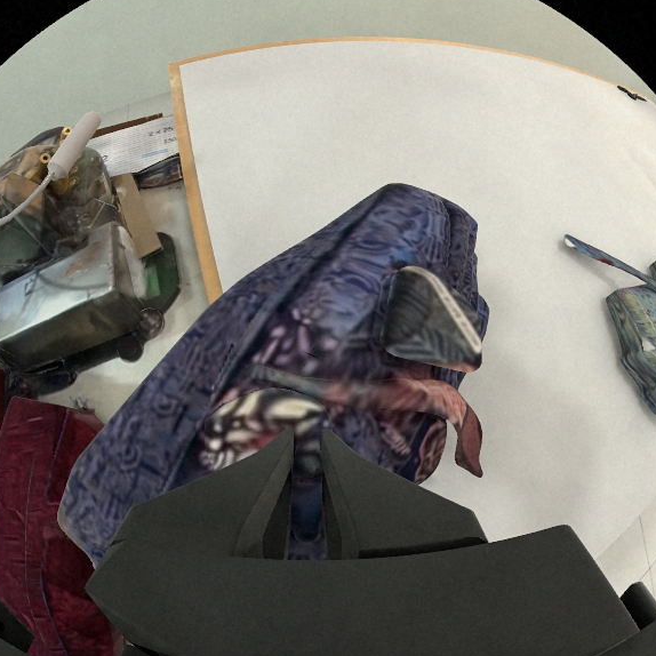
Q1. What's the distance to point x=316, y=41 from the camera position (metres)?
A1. About 0.583 metres.

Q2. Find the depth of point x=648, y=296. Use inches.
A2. Depth: 11.4 inches.

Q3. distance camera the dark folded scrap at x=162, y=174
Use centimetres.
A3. It's roughly 49.0 centimetres from the lens.

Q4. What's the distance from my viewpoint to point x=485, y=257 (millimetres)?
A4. Roughly 336 millimetres.

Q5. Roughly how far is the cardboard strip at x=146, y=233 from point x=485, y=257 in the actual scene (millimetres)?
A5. approx 420 millimetres

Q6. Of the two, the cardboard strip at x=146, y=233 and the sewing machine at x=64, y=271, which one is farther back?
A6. The cardboard strip is further.

